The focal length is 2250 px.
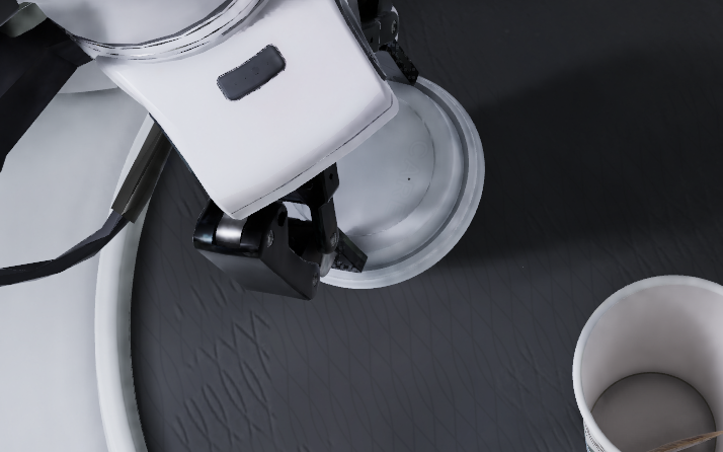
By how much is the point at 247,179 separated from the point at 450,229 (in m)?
0.212

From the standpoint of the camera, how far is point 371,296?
1.061m

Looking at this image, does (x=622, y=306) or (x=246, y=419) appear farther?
(x=246, y=419)

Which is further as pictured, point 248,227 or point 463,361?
point 463,361

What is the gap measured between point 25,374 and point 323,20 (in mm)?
435

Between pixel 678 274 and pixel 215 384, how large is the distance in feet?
0.739

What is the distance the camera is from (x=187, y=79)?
27.02 inches

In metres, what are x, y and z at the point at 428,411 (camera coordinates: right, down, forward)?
(0.031, 0.086, 1.044)

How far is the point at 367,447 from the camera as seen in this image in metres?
1.039

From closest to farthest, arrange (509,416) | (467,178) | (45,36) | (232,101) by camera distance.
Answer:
(232,101), (45,36), (467,178), (509,416)

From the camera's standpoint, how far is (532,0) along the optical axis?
1.108m

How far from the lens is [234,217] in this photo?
691mm

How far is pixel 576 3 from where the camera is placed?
1.108 m

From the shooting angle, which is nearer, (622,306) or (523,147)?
(622,306)

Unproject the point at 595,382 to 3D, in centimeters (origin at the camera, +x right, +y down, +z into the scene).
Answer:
(10.6, 7.0, 101.1)

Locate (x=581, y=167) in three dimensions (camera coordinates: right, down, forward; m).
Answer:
(0.106, -0.028, 1.081)

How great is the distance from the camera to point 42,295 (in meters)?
1.081

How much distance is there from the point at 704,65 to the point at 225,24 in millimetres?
467

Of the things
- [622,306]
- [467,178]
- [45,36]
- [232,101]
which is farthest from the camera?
[622,306]

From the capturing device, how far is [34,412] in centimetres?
106.3

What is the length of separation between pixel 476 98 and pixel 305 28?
1.368 ft

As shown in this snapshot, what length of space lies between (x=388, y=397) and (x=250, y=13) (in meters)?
0.393

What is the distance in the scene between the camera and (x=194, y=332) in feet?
3.464
